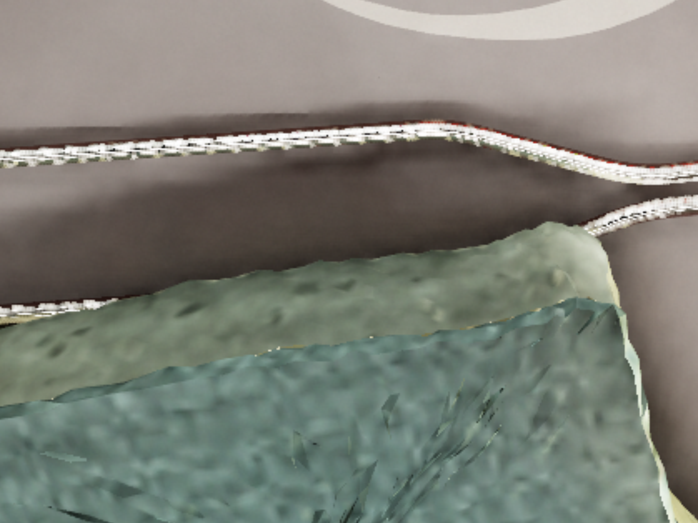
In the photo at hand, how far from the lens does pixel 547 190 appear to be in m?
0.107

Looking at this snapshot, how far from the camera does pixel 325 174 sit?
10.7 cm

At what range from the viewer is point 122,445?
9.7 centimetres

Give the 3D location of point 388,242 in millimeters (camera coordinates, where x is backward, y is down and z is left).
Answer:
(-109, -2, -3)

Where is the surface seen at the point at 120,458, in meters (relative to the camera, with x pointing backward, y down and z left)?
(-0.098, 0.014, 0.016)

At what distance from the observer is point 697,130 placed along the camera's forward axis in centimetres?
10.5

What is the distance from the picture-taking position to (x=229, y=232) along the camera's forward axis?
109 millimetres

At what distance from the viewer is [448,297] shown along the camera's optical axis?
0.324 feet

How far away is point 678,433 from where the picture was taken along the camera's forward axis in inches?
4.55

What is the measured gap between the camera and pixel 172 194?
108mm

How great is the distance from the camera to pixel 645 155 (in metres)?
0.106

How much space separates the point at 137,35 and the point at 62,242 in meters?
0.019

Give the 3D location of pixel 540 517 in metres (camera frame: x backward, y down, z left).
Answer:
(-0.098, 0.018, -0.014)
